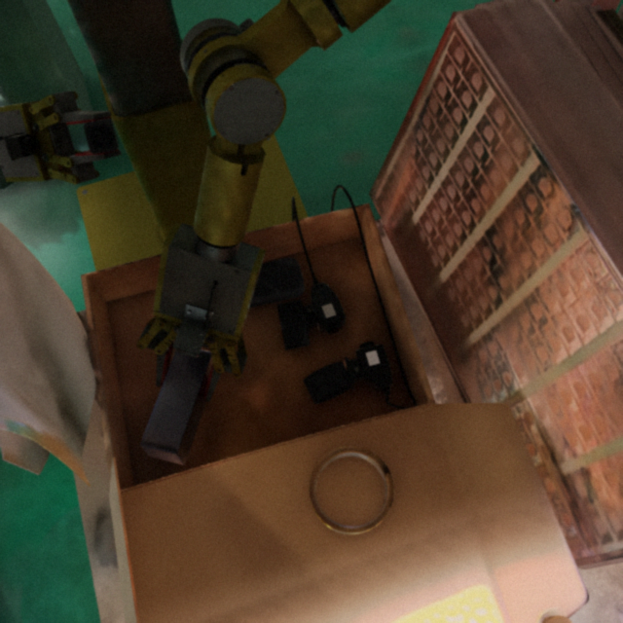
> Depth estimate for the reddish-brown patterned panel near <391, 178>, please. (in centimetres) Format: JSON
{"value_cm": 84.6}
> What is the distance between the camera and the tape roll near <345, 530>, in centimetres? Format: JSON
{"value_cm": 64.4}
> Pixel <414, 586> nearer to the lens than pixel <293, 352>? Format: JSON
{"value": true}
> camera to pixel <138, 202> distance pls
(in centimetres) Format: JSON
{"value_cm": 153.8}
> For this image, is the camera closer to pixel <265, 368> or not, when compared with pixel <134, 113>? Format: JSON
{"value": true}
